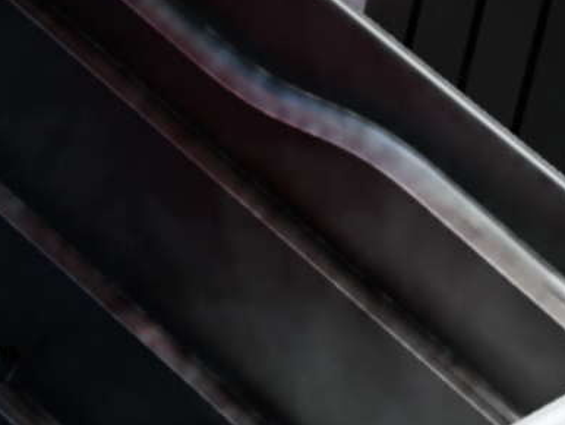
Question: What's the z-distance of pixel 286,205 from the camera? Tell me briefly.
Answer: I'd estimate 18.7 in.

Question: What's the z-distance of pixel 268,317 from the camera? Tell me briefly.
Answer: I'd estimate 19.2 in.

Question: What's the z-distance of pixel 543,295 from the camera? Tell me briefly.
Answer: I'd estimate 17.2 in.

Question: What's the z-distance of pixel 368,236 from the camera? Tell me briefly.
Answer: I'd estimate 18.4 in.

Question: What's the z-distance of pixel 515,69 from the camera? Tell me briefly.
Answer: I'd estimate 20.8 in.

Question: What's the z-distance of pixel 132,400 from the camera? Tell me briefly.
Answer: I'd estimate 20.4 in.

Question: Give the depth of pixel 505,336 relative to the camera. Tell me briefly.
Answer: 17.9 in or so.

